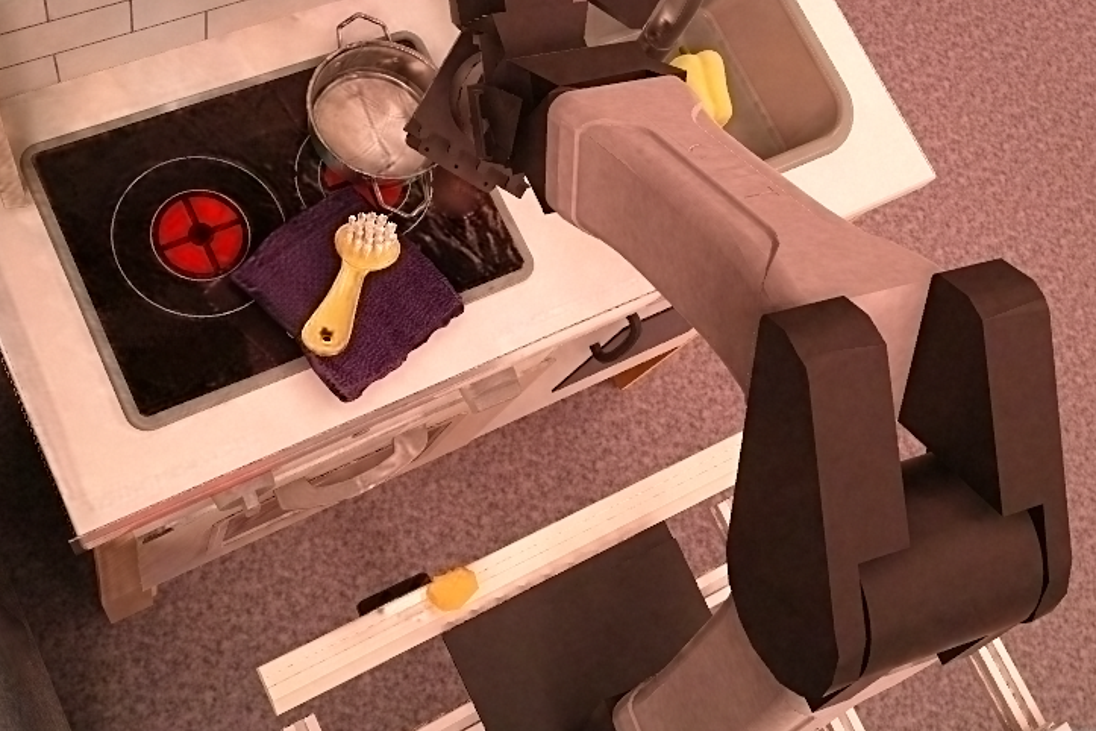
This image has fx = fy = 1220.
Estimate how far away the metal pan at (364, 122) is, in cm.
83.0
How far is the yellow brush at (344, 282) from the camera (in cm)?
76.5
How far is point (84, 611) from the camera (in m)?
1.28
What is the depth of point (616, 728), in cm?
58.9
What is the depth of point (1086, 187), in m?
1.80
